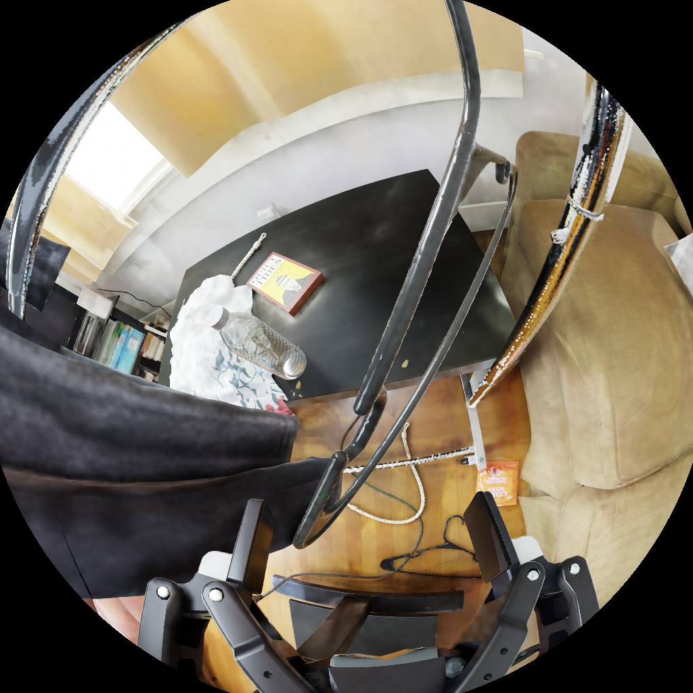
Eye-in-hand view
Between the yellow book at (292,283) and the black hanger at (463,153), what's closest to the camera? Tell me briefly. The black hanger, by the look of it.
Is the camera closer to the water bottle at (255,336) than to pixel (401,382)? Yes.
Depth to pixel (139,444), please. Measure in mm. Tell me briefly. Somewhere near 93mm.
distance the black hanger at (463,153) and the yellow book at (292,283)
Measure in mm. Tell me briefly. Roughly 479mm in a straight line.
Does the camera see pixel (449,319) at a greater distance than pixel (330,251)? No.
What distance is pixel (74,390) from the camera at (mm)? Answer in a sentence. Pixel (74,390) sits about 63mm away.
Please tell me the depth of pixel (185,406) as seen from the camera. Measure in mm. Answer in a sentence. It's 123mm away.
